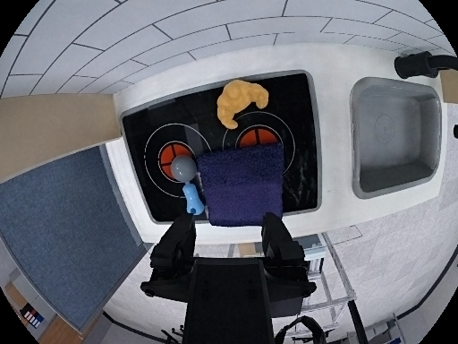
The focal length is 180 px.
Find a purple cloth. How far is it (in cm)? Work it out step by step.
Location: (236, 187)
Edges: (203, 192), (283, 182)
Size in pixels = √((283 − 203)² + (192 − 182)²) = 81 px
Physical size ≈ 10.4 cm
Depth = focal length × physical size / size in pixels = 180 × 10.4 / 81 = 23.1 cm
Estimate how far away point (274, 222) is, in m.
0.119
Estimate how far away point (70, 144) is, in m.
0.143
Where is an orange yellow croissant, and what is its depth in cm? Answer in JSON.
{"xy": [232, 100], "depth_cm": 17.8}
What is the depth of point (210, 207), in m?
0.229
